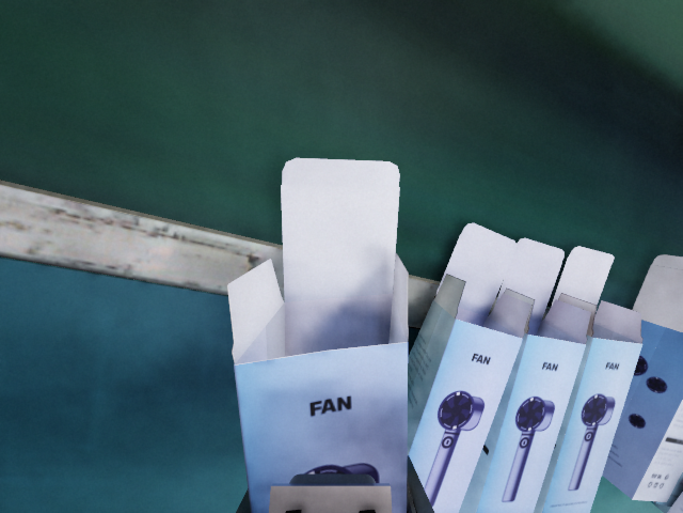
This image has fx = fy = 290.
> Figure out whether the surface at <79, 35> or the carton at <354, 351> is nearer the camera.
The carton at <354, 351>
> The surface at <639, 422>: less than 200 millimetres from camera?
No
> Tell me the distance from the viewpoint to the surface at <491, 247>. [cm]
24.1 centimetres
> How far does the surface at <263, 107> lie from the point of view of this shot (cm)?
18.9 centimetres
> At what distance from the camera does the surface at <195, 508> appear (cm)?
21.7 centimetres
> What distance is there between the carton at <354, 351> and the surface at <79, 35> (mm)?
221 millimetres
